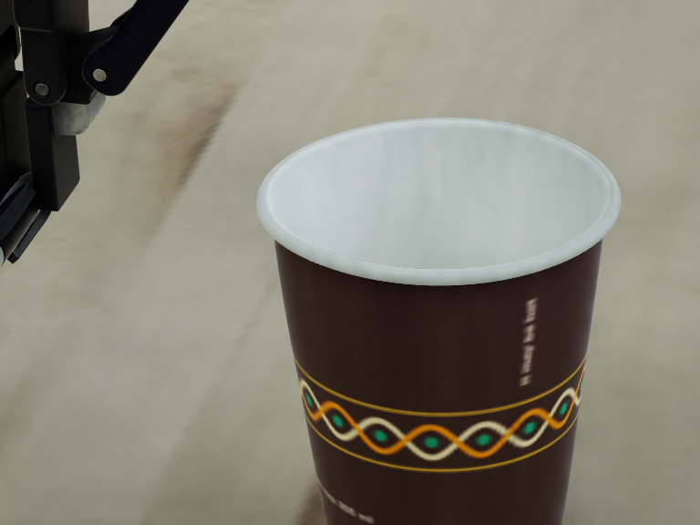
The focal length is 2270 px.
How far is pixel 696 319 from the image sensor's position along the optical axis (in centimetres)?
71.8

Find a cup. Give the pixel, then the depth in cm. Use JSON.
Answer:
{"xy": [482, 252], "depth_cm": 60.6}

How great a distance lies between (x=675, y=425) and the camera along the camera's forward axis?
662 mm

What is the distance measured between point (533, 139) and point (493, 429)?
83mm

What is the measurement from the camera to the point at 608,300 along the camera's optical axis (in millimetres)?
731

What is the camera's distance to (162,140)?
854 mm

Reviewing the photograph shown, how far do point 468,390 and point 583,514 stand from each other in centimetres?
9.7

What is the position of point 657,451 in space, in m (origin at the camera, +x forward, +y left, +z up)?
(0.650, -0.088, -0.054)

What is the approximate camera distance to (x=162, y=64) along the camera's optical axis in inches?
36.29

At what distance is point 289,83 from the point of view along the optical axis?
900 mm

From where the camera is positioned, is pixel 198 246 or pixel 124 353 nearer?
pixel 124 353

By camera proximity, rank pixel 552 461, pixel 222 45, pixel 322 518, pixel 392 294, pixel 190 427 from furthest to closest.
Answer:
pixel 222 45 → pixel 190 427 → pixel 322 518 → pixel 552 461 → pixel 392 294

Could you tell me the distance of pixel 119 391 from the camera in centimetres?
68.9

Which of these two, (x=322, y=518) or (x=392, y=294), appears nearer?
(x=392, y=294)

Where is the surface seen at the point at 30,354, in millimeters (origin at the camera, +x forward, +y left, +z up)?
(711, 100, -29)

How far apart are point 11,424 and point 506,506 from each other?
17.8 cm

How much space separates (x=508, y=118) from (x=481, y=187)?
26.7 cm

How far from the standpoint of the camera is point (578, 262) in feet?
1.769
